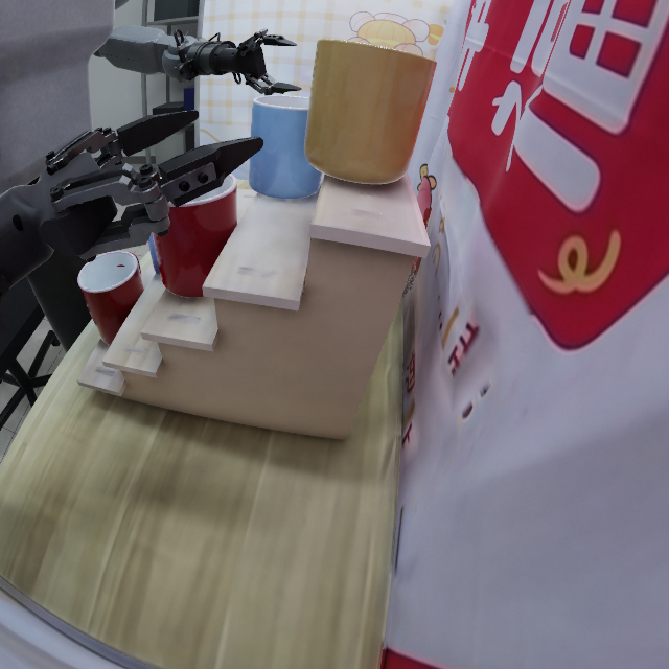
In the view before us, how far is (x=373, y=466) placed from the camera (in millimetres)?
387

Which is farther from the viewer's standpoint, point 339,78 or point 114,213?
point 339,78

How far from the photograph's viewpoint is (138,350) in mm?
317

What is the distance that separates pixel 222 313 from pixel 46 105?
1.281 ft

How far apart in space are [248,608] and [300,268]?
0.323 metres

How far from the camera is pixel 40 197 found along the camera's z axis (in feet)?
0.410

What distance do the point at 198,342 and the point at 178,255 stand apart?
2.91 inches

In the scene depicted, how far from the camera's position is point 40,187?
0.131 metres

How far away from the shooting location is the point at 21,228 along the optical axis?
118 millimetres

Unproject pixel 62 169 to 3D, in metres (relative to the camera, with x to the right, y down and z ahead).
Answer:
(-0.160, -0.097, 0.141)

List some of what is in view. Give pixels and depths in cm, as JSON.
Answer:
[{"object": "tan mug", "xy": [351, 95], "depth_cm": 17.9}, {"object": "wooden tiered shelf", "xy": [283, 368], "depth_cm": 31.0}]

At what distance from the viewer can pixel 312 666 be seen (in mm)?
221

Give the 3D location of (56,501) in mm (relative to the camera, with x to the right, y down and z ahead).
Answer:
(-322, 194, 275)

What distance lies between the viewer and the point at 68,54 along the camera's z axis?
24.4cm

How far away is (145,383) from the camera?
354 millimetres

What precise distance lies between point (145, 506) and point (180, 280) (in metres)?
0.247

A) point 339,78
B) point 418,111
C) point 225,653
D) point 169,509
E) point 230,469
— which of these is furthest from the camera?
point 230,469

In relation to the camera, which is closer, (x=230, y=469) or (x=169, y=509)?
(x=169, y=509)
